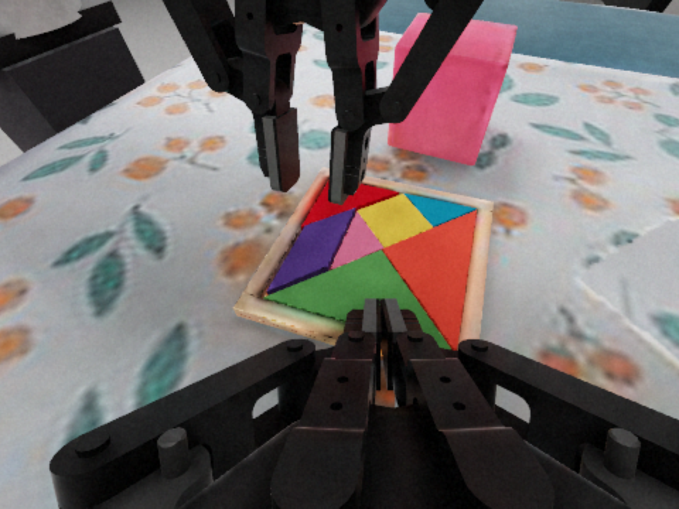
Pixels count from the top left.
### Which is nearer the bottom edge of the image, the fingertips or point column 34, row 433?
point column 34, row 433

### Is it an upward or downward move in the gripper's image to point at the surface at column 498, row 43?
up

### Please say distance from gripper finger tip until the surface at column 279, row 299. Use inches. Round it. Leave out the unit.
2

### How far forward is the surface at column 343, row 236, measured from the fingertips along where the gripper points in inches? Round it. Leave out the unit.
2

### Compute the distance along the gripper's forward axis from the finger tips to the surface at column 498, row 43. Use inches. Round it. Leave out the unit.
4

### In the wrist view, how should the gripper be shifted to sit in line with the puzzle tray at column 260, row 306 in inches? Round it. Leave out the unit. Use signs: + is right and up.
-2, 0

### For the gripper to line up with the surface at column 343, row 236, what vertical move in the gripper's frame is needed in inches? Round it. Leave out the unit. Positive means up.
1

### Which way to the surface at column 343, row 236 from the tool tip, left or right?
left

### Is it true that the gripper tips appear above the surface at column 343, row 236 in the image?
no

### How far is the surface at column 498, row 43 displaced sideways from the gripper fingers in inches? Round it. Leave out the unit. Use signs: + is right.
3

